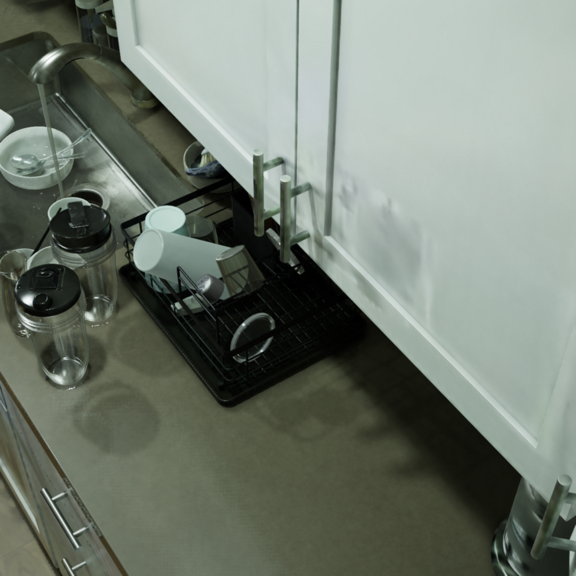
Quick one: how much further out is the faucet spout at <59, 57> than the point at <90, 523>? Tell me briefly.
That's about 0.44 meters.
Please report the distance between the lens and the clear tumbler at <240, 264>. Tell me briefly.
Looks like 1.54 meters.
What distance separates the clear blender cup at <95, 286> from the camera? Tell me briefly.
The depth is 1.68 meters.
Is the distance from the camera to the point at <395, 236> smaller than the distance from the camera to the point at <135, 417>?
yes
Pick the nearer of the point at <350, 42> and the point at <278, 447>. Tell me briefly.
The point at <350, 42> sits closer.
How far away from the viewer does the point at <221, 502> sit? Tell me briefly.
It's roughly 1.53 meters from the lens.
